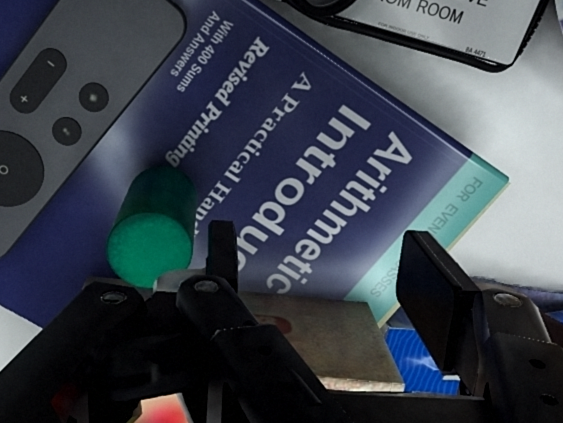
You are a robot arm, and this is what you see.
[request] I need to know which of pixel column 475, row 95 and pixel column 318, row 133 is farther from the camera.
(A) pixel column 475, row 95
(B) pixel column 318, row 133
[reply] (A) pixel column 475, row 95
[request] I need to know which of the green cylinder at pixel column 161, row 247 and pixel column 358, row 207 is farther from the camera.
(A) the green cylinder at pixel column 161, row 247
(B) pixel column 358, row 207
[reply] (B) pixel column 358, row 207
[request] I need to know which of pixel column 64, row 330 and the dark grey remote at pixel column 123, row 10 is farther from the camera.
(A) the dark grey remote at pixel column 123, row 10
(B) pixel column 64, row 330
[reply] (A) the dark grey remote at pixel column 123, row 10
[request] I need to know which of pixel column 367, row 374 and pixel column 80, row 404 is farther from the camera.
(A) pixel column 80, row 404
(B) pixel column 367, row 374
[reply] (B) pixel column 367, row 374
